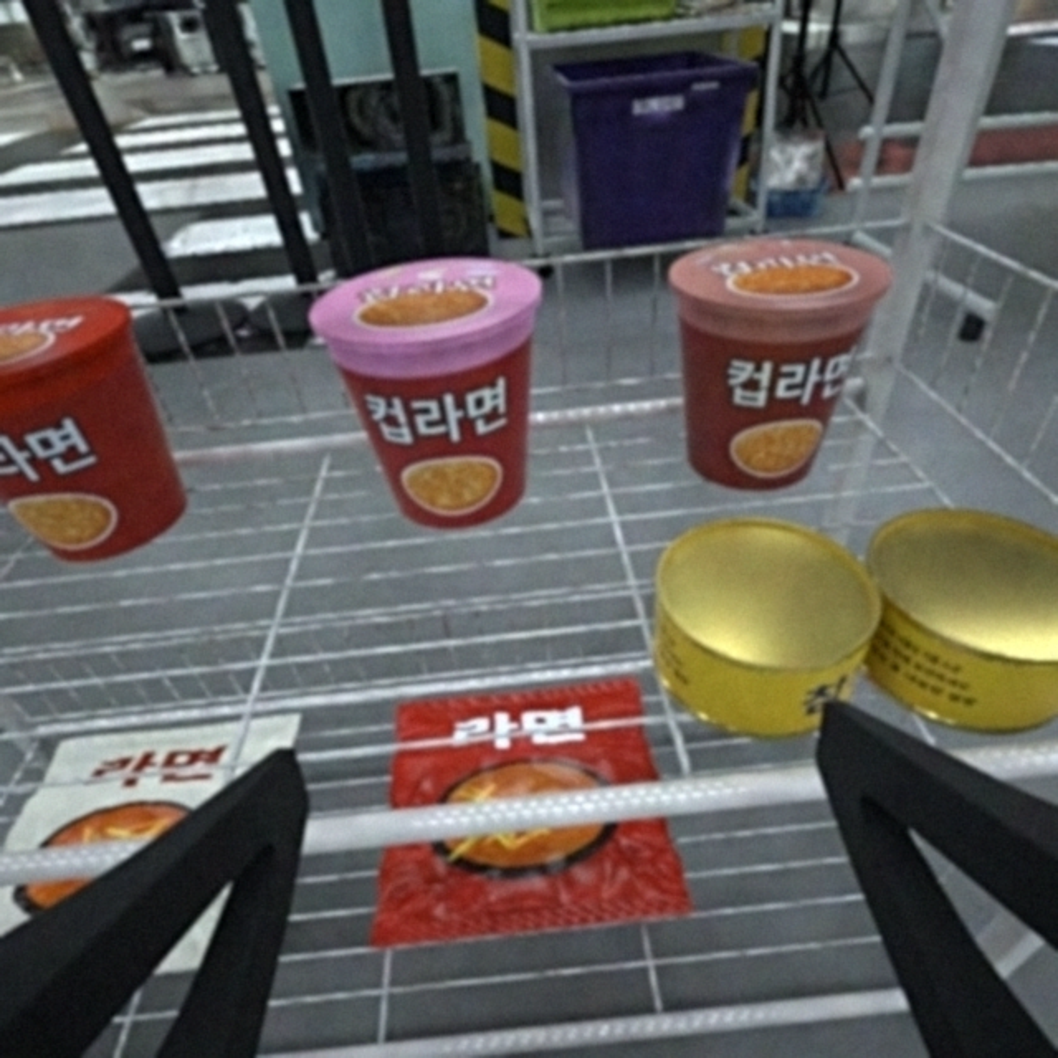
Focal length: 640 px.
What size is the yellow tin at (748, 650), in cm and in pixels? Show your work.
True span: about 8.4 cm
Edge pixels: (722, 732), (791, 524)
Span in the image = sqrt((791 - 722)^2 + (732 - 524)^2) = 219 px
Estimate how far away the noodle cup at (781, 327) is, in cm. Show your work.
True span: about 12.2 cm
Edge pixels: (781, 240), (781, 488)
Span in the image = 488 - 240 = 248 px
Distance from the camera = focal length * true span / span in the image = 640 * 12.2 / 248 = 31.5 cm
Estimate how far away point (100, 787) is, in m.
0.482
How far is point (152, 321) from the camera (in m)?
1.451
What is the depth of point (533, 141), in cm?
140.2
